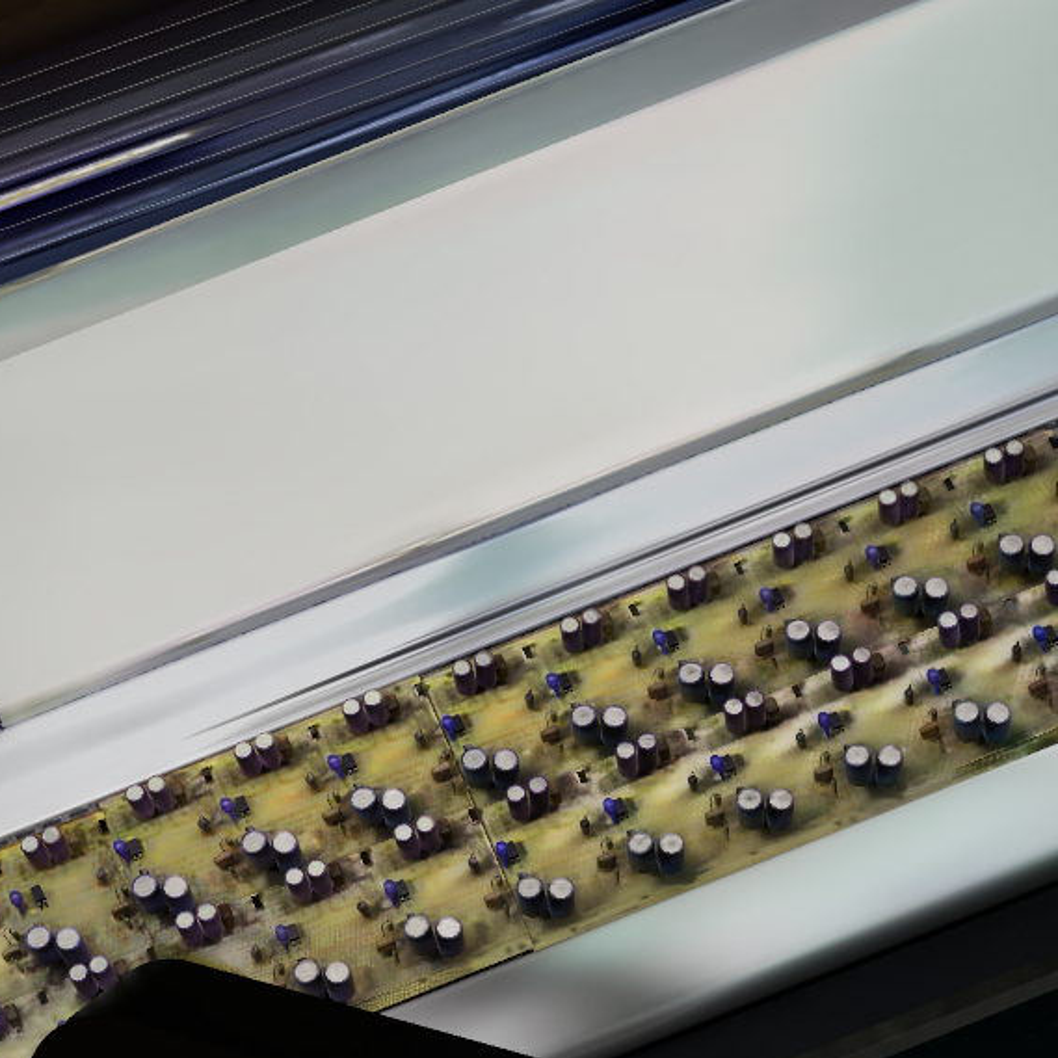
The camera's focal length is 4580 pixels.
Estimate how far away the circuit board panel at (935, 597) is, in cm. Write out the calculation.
True size ~ 13.6 cm
Endpoints: (892, 488), (1002, 764)
Size in the image = sqrt((1002 - 892)**2 + (764 - 488)**2) = 297 px
Distance = focal length * true size / size in the image = 4580 * 13.6 / 297 = 209.7 cm
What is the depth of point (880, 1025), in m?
2.073
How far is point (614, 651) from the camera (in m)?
2.034
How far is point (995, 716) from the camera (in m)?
1.973
